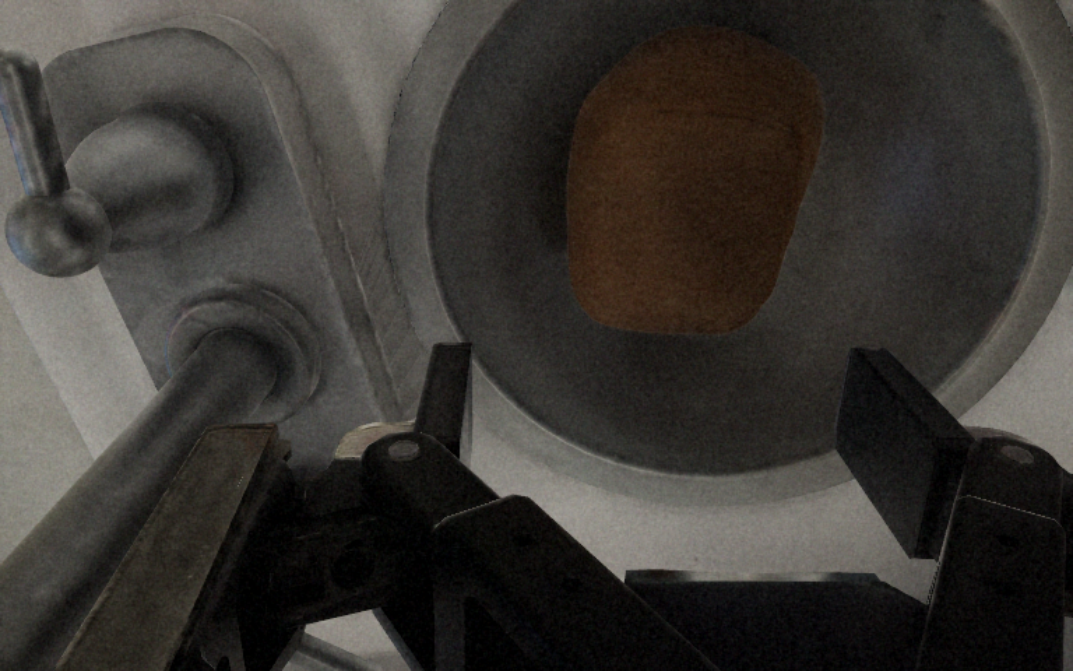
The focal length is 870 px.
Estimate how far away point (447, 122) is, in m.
0.205
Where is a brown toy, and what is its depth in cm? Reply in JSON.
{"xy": [732, 150], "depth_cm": 18.8}
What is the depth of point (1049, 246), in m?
0.203
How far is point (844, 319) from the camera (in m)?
0.257
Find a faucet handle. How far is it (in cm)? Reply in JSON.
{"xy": [162, 146], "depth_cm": 17.9}
